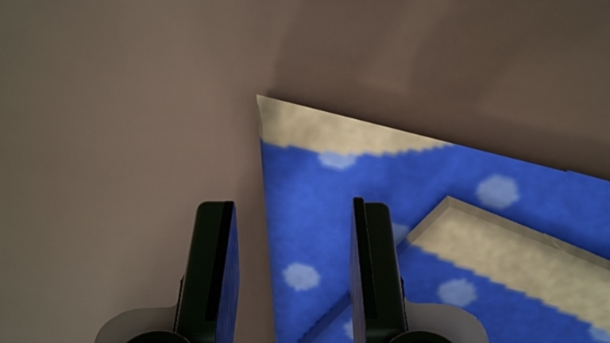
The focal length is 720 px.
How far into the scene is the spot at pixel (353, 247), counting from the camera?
Maybe 137 mm.

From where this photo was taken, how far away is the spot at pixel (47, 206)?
183 mm.

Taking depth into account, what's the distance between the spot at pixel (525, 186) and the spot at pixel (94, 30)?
It comes to 99 mm.

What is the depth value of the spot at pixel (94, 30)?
Approximately 155 mm.

